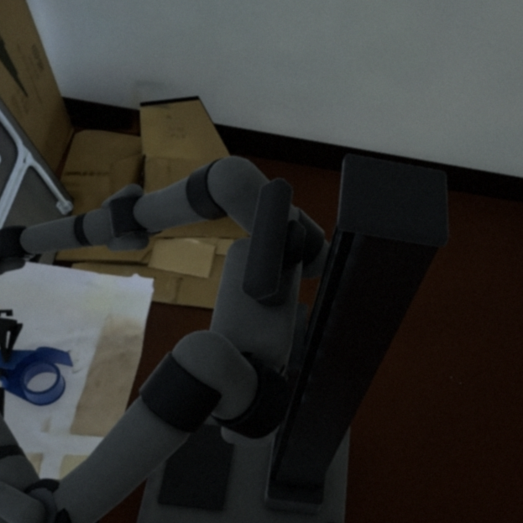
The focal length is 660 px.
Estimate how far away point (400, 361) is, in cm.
206.7
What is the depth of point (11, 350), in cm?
127.9
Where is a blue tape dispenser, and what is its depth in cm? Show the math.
Pixel: (14, 379)
Endpoints: (29, 350), (32, 403)
Size in pixels = sqrt((32 - 29)^2 + (403 - 350)^2) = 53 px
Real size: about 10.4 cm
Depth = focal length * real size / size in pixels = 660 * 10.4 / 53 = 129.5 cm
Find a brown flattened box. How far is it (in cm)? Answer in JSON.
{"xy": [5, 44], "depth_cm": 185.5}
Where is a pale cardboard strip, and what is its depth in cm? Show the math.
Pixel: (184, 255)
Endpoints: (152, 249), (212, 261)
Size in pixels = sqrt((212 - 152)^2 + (261 - 249)^2) = 61 px
Real size: about 19.3 cm
Depth = focal length * real size / size in pixels = 660 * 19.3 / 61 = 208.8 cm
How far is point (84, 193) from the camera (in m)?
2.218
